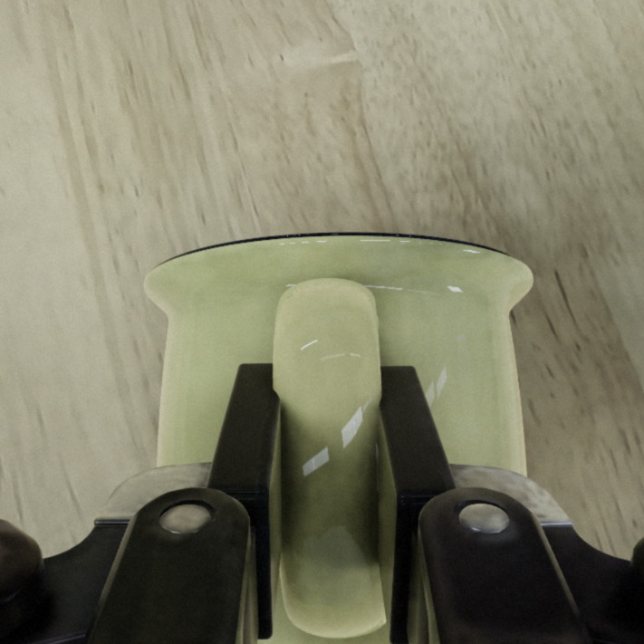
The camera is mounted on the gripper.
Give me the direct distance from the spot at pixel (383, 73) to the spot at pixel (432, 425). Report lengths in mm.
Answer: 188 mm
Give me the direct distance from the spot at pixel (6, 206) to the spot at pixel (280, 54). Report lengths in mm.
Answer: 110 mm
Give me the direct distance from the spot at pixel (69, 45) to the spot at pixel (441, 452). Report lengths in mm.
Answer: 231 mm
Estimate how far from the lens the spot at pixel (280, 54) is. Report lengths in mm.
Answer: 250 mm
Can you see whether the spot at pixel (432, 425) or the spot at pixel (6, 206) is farther from the camera?
Answer: the spot at pixel (6, 206)
Give me the range from the camera to the spot at pixel (139, 266). Report lengths in mm.
Answer: 232 mm
Can you tell if the spot at pixel (383, 73) is closer to the camera than the spot at pixel (441, 452)? Reply YES or NO.
Answer: NO
How far is the spot at pixel (69, 45) from where the picture was taken (mm)?
Answer: 252 mm
